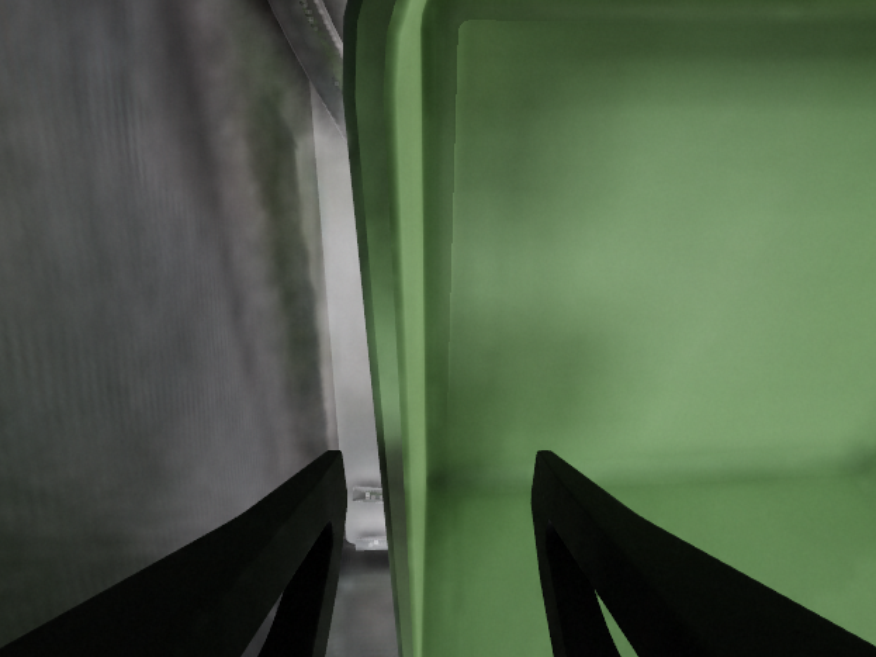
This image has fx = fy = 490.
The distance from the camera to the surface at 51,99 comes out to 8.4 cm.
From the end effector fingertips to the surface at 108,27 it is 11.4 cm.
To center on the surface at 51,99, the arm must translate left.
